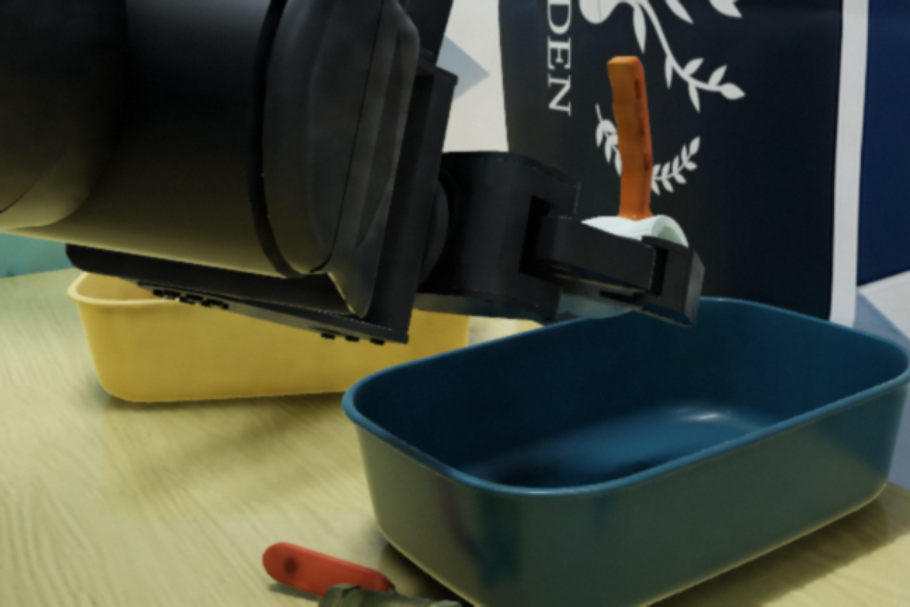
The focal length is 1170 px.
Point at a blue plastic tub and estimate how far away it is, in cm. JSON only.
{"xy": [480, 498], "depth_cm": 41.4}
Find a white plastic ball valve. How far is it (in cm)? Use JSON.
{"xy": [628, 72], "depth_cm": 51.5}
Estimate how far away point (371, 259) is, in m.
0.307
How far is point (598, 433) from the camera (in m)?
0.605
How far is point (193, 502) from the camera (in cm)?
55.7
